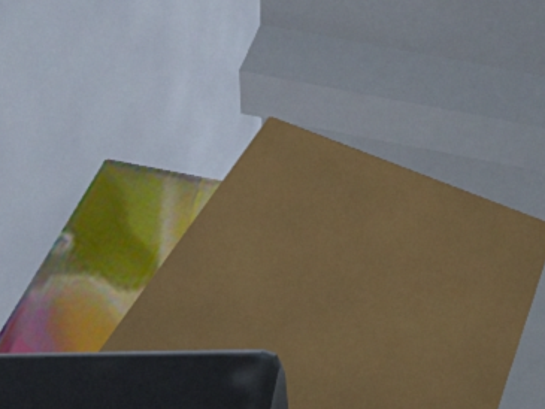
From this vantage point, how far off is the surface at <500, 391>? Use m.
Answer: I'd estimate 0.154 meters.
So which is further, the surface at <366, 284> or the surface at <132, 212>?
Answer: That would be the surface at <132, 212>.
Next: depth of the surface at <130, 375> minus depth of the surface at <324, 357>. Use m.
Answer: Around -0.136 meters, I think.
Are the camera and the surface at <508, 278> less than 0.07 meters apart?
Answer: No.
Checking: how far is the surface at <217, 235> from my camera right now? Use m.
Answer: Approximately 0.179 meters.
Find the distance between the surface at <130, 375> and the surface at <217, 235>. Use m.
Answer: I get 0.155 meters.
